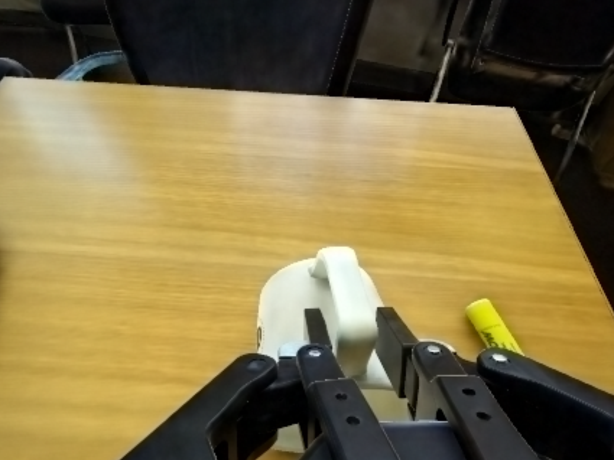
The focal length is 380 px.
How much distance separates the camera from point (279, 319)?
203mm

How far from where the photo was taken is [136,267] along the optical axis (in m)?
0.299

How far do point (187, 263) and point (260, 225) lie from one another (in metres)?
0.072

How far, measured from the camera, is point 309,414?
9.9 cm

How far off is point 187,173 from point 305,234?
5.30 inches

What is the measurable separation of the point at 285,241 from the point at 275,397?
0.222 meters

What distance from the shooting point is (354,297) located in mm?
157

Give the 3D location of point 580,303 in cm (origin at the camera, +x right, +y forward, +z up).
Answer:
(21.4, 31.2, -6.0)

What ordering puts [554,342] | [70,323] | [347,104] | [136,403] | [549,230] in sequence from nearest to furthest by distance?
[136,403] → [70,323] → [554,342] → [549,230] → [347,104]

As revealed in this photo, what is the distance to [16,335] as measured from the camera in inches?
10.04

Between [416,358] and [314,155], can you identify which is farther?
[314,155]

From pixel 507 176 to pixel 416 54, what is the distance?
1.541 m

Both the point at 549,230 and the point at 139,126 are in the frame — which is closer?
the point at 549,230

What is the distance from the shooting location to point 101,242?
312mm

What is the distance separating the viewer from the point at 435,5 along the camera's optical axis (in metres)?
1.606

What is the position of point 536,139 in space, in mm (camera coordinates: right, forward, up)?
(957, 1712, 372)

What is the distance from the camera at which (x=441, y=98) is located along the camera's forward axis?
1.860 m
